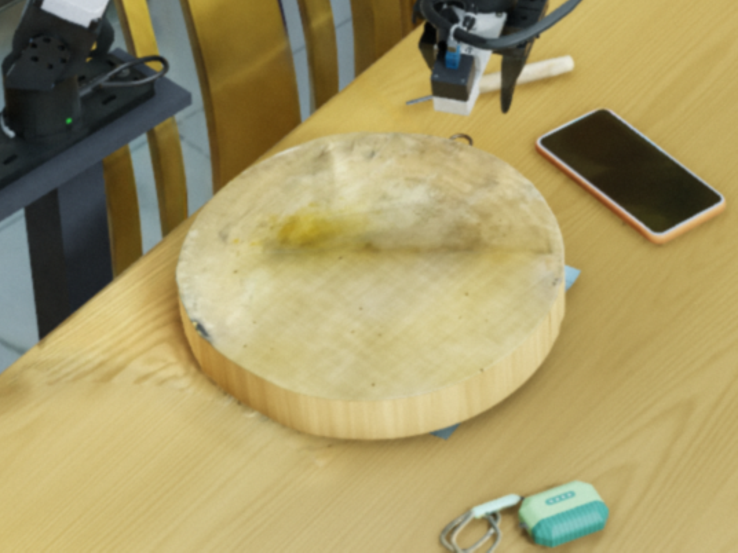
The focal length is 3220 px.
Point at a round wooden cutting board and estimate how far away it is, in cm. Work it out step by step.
Pixel: (468, 259)
Edge pixels: (176, 285), (564, 285)
Span in the image = 564 − 176 = 388 px
Real span ≈ 30.4 cm
Depth = focal length × real span / span in the image = 3220 × 30.4 / 388 = 252.3 cm
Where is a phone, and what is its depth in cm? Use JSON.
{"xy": [665, 201], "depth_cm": 266.0}
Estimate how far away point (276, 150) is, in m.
2.733
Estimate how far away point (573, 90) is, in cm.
279.3
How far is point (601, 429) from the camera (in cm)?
246.6
